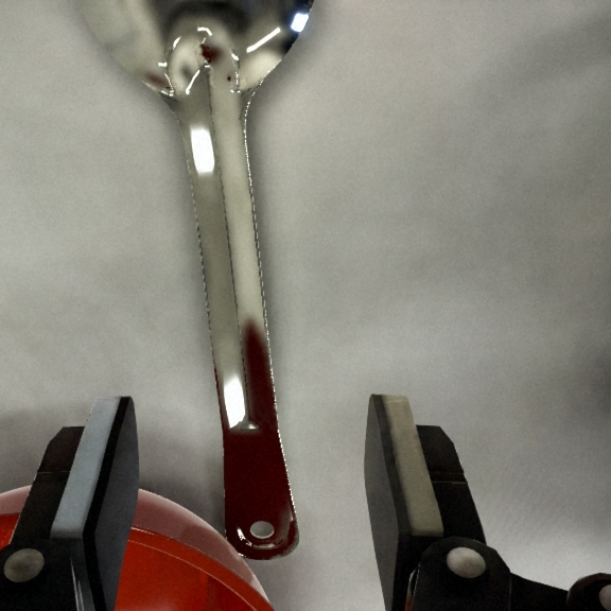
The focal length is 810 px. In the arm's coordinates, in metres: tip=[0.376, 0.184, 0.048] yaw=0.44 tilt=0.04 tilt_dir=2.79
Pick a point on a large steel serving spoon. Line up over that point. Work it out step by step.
Large steel serving spoon: pixel (189, 65)
Where the gripper would land: (268, 212)
Gap right in the image ~ -0.020 m
Gap up in the image ~ 0.049 m
Image right, in the arm's axes = (cos(yaw), sin(yaw)) = (cos(0.44), sin(0.44)) = (0.905, 0.426)
Image up, in the arm's axes = (-sin(yaw), cos(yaw)) = (-0.426, 0.905)
Move = gap right * image right + gap up * image up = -0.020 * (0.905, 0.426) + 0.049 * (-0.426, 0.905) = (-0.039, 0.036) m
Goal = tip + move = (0.376, 0.184) + (-0.039, 0.036) = (0.337, 0.220) m
Distance to move = sqrt((-0.039)**2 + 0.036**2) = 0.053 m
Lined up already (within 0.02 m)? 0.053 >= 0.02, so no
